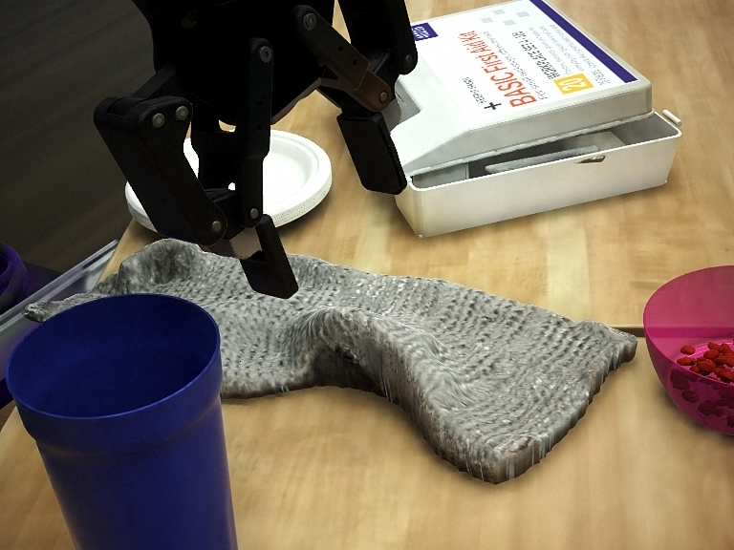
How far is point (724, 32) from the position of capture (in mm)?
1122

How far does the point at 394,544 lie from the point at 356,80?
245 millimetres

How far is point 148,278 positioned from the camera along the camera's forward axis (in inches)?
31.42

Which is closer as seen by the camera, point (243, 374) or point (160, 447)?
point (160, 447)

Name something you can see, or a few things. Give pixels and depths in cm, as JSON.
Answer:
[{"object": "blue cup", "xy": [144, 475], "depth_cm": 48.0}]

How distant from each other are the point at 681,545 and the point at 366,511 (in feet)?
0.515

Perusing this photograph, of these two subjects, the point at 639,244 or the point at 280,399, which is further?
the point at 639,244

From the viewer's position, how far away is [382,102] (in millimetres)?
490

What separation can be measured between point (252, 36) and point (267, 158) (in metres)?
0.514

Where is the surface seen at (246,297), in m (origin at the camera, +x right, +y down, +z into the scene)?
(-0.075, 0.014, 0.750)

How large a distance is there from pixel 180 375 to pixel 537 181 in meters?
0.383

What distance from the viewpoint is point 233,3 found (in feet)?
1.388

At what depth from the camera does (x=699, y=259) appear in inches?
31.28

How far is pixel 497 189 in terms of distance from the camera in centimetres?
83.9

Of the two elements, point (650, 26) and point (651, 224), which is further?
point (650, 26)

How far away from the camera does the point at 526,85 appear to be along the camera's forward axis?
87.5cm

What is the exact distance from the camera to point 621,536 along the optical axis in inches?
23.14

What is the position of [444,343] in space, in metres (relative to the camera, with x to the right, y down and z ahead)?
(0.046, 0.040, 0.710)
